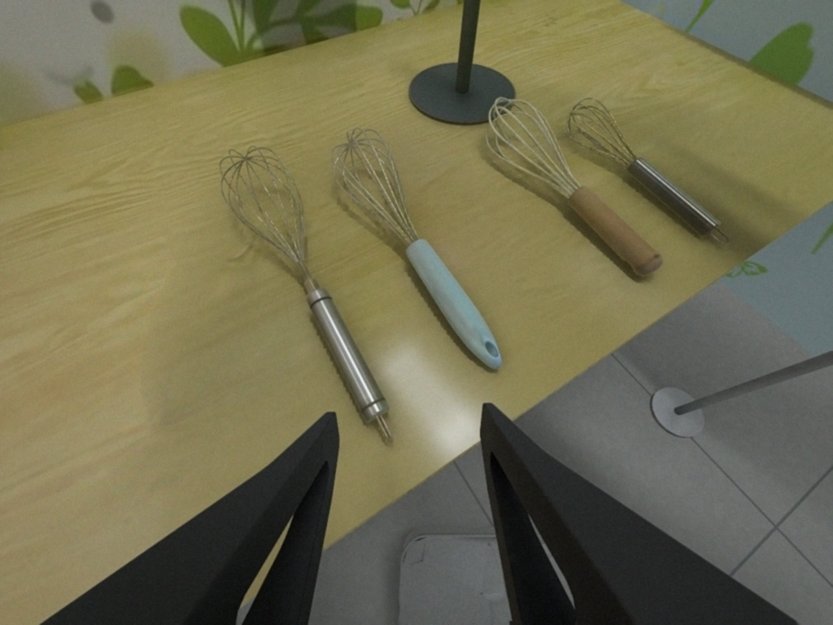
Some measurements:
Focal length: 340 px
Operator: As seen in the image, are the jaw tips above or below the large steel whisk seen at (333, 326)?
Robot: below
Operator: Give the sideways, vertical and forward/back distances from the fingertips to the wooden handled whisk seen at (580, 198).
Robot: right by 16.1 cm, up by 3.4 cm, forward by 25.3 cm
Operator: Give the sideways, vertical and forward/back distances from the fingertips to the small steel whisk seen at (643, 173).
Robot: right by 24.1 cm, up by 5.3 cm, forward by 29.5 cm
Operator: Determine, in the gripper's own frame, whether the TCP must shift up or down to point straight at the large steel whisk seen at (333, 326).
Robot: down
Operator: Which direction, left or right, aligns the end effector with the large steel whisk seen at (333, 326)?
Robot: left
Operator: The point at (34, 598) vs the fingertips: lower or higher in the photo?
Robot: lower
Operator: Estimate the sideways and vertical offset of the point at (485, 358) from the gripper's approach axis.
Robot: right by 5.6 cm, down by 6.5 cm
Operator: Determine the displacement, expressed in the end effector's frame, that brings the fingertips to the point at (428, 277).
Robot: right by 1.4 cm, down by 1.8 cm, forward by 18.0 cm
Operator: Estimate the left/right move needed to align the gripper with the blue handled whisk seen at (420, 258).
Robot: right by 0.7 cm
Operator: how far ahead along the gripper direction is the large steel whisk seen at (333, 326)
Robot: about 14.0 cm
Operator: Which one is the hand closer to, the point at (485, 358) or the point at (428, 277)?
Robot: the point at (485, 358)
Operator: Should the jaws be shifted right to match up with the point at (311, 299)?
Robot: no
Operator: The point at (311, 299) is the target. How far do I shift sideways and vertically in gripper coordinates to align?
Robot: left by 7.8 cm, down by 2.8 cm
